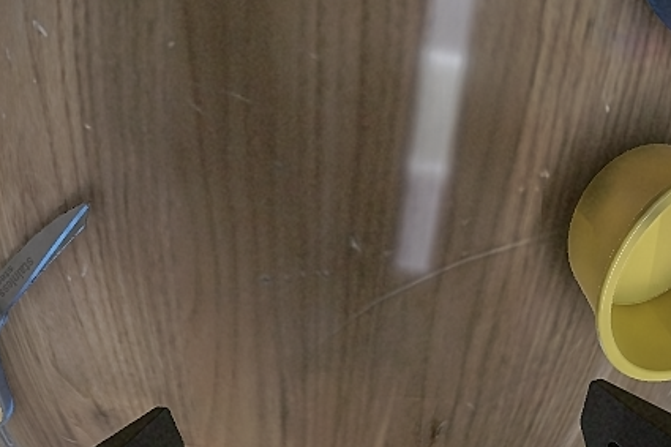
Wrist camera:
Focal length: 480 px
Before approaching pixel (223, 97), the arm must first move 0.049 metres left and 0.061 metres up.
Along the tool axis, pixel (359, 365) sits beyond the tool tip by 0.086 metres.
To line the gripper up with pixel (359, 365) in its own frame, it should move 0.006 metres left and 0.053 metres down.
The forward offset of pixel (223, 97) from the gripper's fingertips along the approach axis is 0.081 metres.
